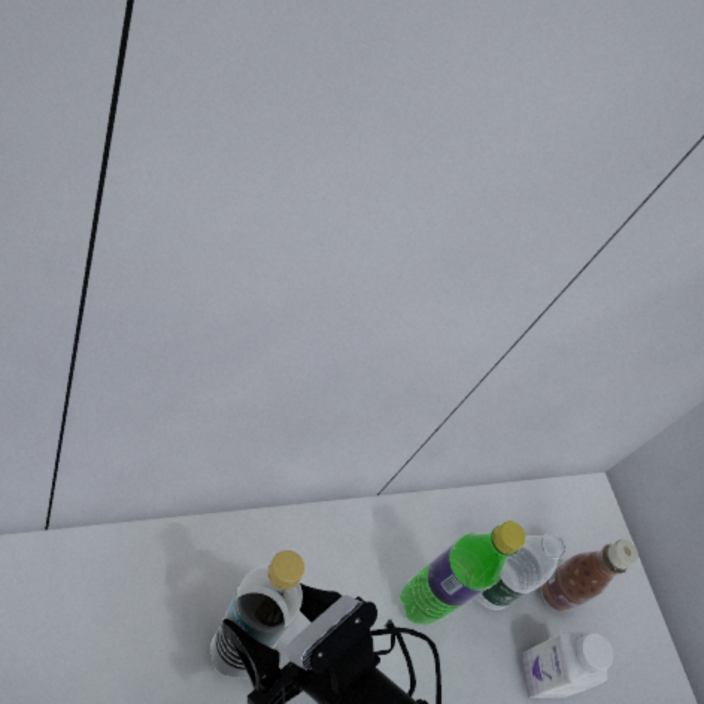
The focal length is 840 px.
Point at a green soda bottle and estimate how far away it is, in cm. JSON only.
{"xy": [460, 576], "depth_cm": 90.0}
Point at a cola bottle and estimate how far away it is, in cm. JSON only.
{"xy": [263, 609], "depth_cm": 75.9}
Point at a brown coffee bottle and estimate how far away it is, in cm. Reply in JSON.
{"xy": [586, 572], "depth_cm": 103.5}
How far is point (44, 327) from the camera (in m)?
0.606
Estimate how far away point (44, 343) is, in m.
0.623
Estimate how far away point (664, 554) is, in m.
1.167
